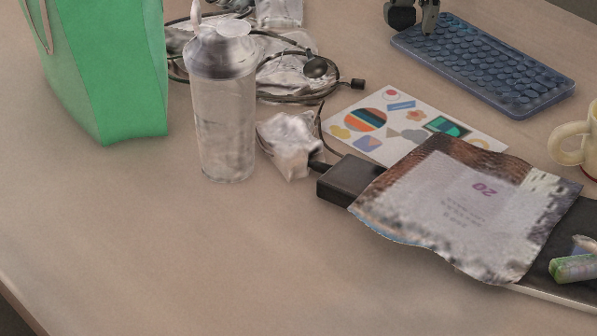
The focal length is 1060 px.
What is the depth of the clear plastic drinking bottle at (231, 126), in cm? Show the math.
True size: about 7.6 cm
Endpoints: (196, 128), (255, 125)
Size in pixels = sqrt((255 - 196)^2 + (128 - 125)^2) = 59 px
Distance from the camera = focal length * true size / size in pixels = 1060 * 7.6 / 59 = 136.5 cm
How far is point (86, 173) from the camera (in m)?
1.41
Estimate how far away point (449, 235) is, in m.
1.25
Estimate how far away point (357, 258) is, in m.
1.27
